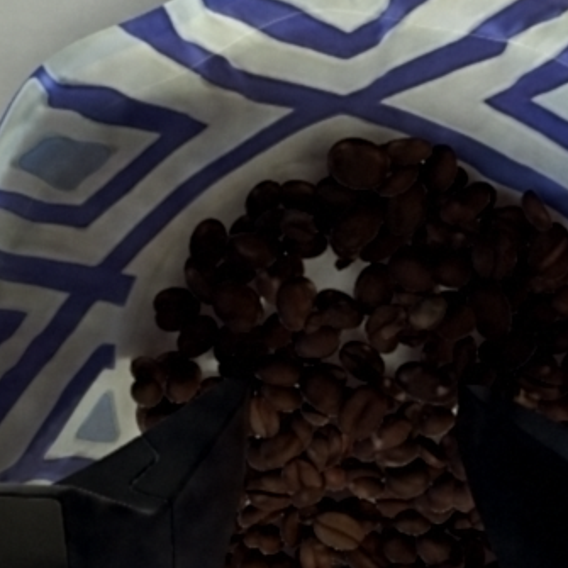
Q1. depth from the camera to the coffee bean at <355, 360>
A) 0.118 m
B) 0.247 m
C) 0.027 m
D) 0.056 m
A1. A

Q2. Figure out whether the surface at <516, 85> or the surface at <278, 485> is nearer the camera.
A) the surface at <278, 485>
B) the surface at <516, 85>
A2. B

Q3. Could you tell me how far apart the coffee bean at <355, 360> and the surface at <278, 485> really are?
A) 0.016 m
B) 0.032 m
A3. B

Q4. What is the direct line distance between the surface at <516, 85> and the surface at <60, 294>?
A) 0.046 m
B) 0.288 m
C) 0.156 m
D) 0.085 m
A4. D

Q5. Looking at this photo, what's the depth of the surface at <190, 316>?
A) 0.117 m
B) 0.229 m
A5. A

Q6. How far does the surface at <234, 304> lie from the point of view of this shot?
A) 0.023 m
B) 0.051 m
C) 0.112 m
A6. C

